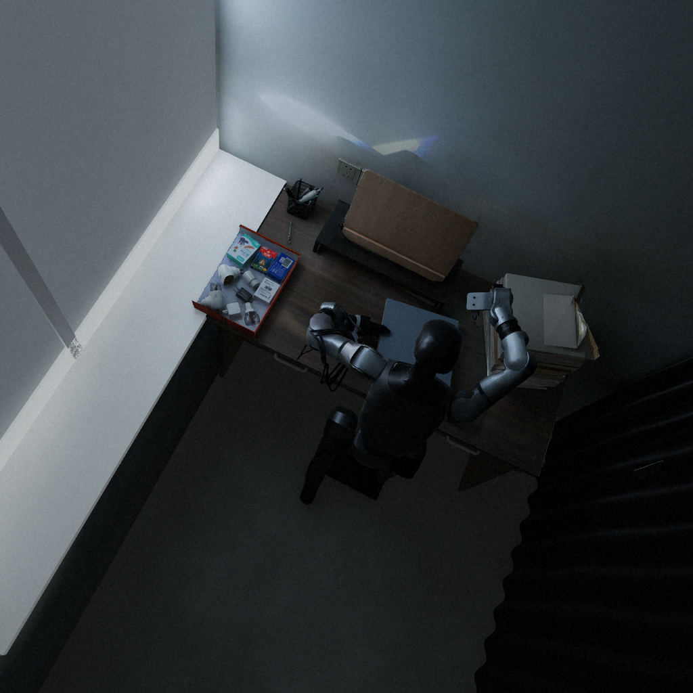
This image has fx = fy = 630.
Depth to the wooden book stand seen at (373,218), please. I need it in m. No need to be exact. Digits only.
2.0
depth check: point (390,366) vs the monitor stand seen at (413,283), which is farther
monitor stand seen at (413,283)
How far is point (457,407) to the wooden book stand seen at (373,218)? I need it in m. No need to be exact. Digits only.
0.7
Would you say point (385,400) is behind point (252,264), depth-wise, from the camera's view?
No.
